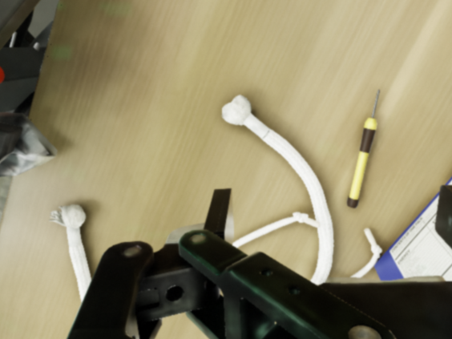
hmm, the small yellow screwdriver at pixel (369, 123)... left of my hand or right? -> Right, judging by the image.
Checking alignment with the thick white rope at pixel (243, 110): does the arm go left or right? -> The answer is left.
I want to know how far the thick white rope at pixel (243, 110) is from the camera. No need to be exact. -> It's 12 in away.
